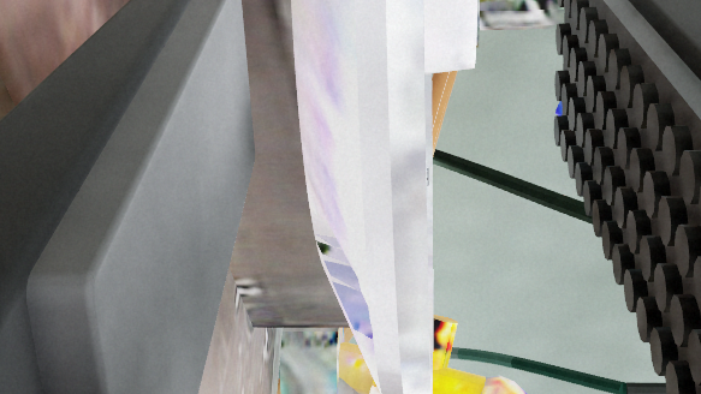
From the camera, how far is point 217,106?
89 mm

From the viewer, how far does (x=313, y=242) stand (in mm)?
215

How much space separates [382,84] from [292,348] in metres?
0.20

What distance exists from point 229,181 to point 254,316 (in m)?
0.16

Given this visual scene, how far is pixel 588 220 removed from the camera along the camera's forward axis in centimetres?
67.0

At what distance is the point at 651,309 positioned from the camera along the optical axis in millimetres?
75

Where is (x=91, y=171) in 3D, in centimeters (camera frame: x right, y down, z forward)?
(-1.4, -0.1, 6.1)

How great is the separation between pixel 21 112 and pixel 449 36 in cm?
9.7

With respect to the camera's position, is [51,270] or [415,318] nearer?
[51,270]

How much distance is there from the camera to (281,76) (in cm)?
16.5

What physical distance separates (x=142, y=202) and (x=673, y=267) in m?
0.03

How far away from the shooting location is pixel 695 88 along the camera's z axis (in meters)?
0.07

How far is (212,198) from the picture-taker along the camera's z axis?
84 millimetres

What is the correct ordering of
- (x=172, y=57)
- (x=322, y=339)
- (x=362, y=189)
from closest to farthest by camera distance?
(x=172, y=57)
(x=362, y=189)
(x=322, y=339)

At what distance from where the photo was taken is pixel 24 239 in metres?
0.05

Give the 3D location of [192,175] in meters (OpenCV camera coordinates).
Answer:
(-0.011, -0.001, 0.076)

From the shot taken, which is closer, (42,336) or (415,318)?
(42,336)
